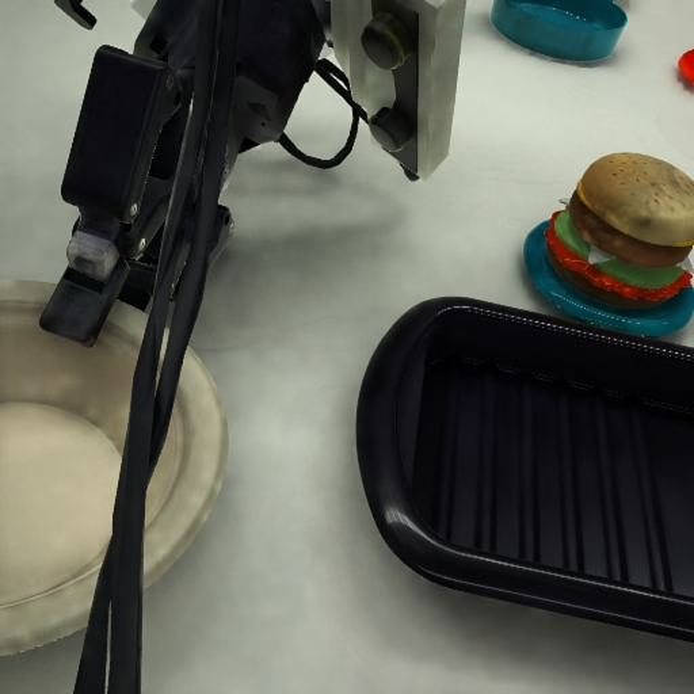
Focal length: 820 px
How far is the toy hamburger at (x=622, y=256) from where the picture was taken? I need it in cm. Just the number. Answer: 41.2
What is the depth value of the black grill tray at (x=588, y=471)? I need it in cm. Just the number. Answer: 35.5
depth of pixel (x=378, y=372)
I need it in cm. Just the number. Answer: 33.7
